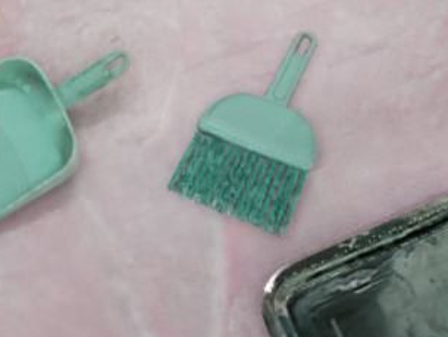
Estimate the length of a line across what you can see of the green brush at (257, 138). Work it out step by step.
Physical span ≈ 19.8 cm
Edge pixels: (224, 213), (305, 31)
Span in the image = √((305 - 224)² + (213 - 31)²) = 199 px
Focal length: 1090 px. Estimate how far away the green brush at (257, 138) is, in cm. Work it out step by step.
Distance from the camera = focal length · physical span / span in the image = 1090 · 19.8 / 199 = 108.5 cm
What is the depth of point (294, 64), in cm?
104.8
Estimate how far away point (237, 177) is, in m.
1.023
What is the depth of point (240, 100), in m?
1.041
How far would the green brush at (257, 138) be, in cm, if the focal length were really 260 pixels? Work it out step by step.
Distance from the camera = focal length · physical span / span in the image = 260 · 19.8 / 199 = 25.9 cm
